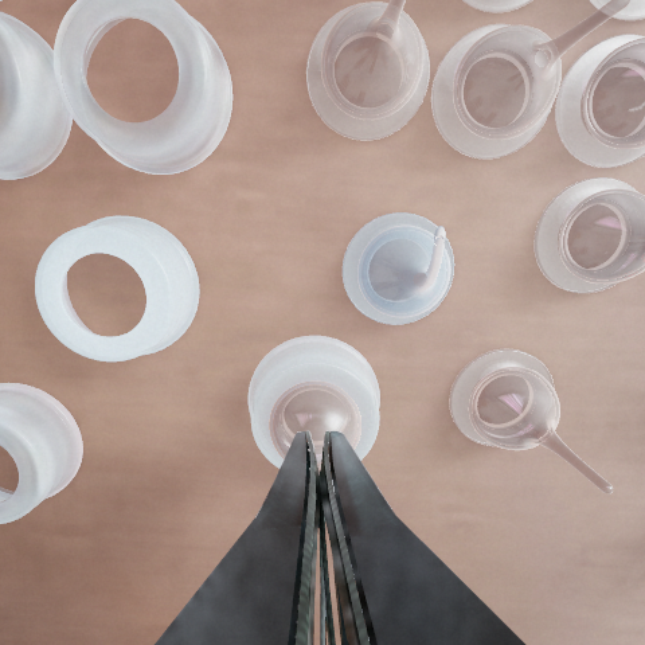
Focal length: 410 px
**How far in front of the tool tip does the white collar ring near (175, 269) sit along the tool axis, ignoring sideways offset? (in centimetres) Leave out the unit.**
4.1

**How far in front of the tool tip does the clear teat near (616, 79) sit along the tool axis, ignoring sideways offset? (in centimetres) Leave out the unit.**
4.9

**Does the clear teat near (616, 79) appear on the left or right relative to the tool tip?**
right

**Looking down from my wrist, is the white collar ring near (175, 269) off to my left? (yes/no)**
yes

